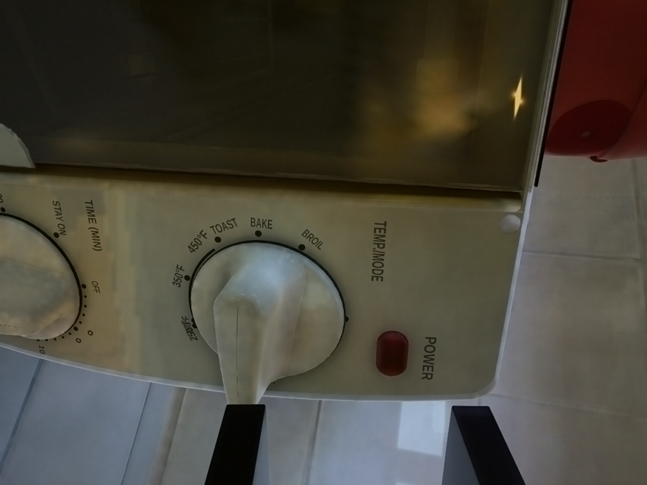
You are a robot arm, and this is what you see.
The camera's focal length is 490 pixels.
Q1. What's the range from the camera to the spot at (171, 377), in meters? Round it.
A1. 0.15 meters

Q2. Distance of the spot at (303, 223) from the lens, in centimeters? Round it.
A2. 12 centimeters

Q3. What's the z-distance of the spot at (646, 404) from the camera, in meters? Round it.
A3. 0.33 meters

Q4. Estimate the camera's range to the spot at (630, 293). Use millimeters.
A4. 356 millimeters

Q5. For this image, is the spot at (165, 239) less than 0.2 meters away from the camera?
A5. Yep

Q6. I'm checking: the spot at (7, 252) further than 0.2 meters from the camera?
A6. Nope

